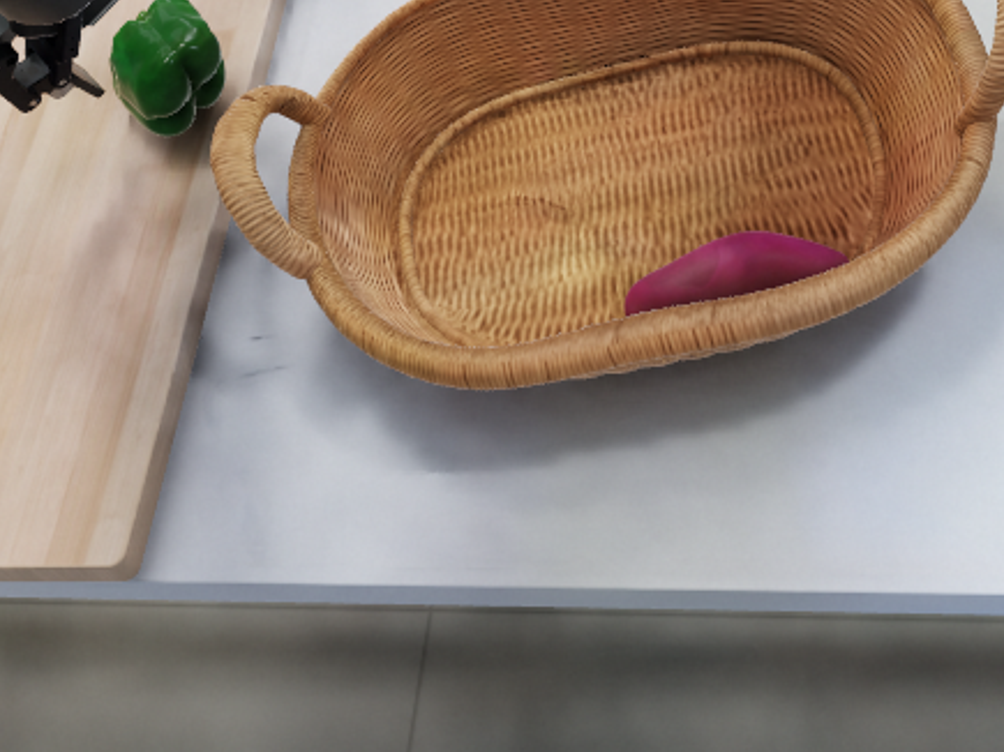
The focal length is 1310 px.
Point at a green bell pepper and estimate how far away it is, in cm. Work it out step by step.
Position in the image: (188, 65)
Edge pixels: (125, 23), (208, 106)
Span in pixels = √((208 − 125)² + (106 − 23)²) = 117 px
True span ≈ 6.6 cm
Depth = focal length × true span / span in pixels = 1310 × 6.6 / 117 = 73.9 cm
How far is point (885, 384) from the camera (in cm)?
65.2
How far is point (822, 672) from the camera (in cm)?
115.7
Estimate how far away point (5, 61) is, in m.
0.67
